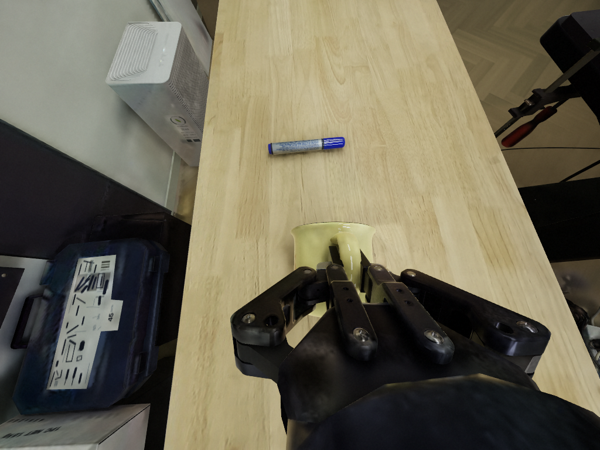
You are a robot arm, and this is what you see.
I need to know which is nearer the camera, pixel [307, 237] or the tool case seen at [122, 298].
Pixel [307, 237]
I need to know which is nearer the camera, the air purifier seen at [159, 64] or the blue marker pen seen at [299, 147].
The blue marker pen
I need to know which is nearer the camera, pixel [431, 13] or pixel [236, 238].
Pixel [236, 238]
